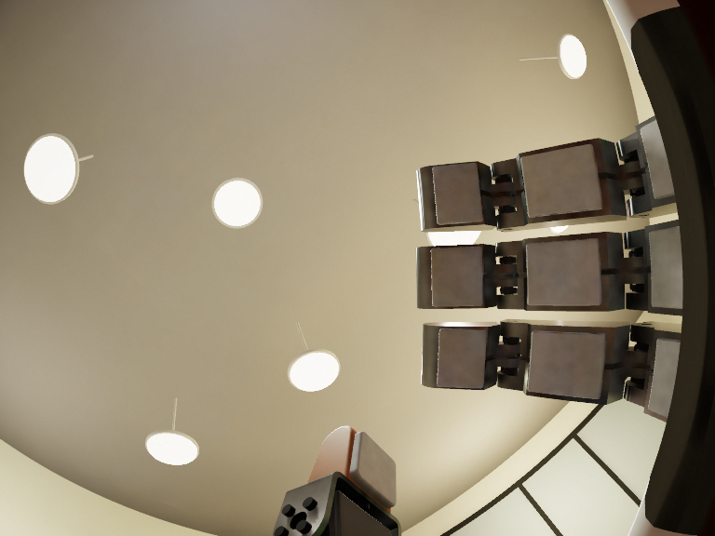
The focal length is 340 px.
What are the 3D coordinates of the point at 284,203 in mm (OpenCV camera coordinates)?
(-304, -269, 1354)

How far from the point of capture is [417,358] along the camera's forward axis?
6.613 ft

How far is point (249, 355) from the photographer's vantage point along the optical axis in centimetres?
159.8

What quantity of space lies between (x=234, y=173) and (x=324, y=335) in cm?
91.8

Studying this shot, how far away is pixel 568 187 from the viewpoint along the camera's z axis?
111 mm

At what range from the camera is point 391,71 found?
1257mm

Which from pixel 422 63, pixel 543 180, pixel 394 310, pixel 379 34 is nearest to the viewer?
pixel 543 180

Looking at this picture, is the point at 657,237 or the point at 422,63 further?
the point at 422,63

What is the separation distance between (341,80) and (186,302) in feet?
3.838

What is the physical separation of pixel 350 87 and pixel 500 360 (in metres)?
1.351

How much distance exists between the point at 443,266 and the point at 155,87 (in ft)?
4.407

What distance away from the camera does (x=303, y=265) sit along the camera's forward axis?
150.0 centimetres

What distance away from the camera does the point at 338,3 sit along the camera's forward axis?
1.061 metres

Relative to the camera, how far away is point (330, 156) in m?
1.338

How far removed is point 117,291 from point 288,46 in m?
1.265

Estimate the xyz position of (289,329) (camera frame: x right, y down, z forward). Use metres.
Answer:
(-0.338, 0.306, 1.614)

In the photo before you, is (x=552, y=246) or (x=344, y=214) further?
(x=344, y=214)

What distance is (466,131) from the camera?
149.2 cm

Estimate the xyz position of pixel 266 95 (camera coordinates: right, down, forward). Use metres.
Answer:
(-0.351, -0.668, 1.146)

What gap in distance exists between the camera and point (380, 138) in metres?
1.372

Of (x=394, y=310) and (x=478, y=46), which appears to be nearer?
(x=478, y=46)

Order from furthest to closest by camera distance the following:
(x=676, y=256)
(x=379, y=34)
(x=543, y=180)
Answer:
(x=379, y=34)
(x=543, y=180)
(x=676, y=256)

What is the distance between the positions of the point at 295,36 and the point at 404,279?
1.258m
